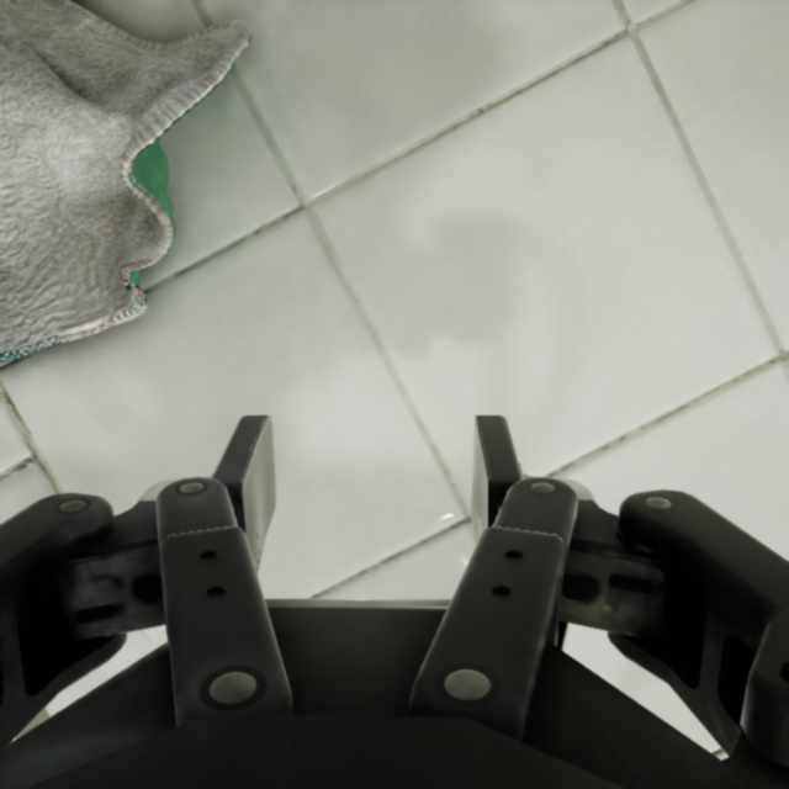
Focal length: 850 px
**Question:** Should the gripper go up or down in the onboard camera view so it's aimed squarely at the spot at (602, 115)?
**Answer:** Up, in its own frame.

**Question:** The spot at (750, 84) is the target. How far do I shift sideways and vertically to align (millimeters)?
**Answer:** Move 113 millimeters to the right and 81 millimeters up to align with the spot at (750, 84).

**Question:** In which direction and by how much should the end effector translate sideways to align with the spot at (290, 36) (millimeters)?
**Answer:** Should be 27 millimeters to the left.

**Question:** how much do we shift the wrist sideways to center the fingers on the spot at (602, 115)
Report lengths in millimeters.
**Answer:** My estimate is 68 millimeters to the right.

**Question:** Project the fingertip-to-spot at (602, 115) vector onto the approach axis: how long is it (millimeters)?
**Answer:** 96 millimeters ahead.

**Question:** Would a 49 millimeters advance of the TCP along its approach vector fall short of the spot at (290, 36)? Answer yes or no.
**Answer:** Yes

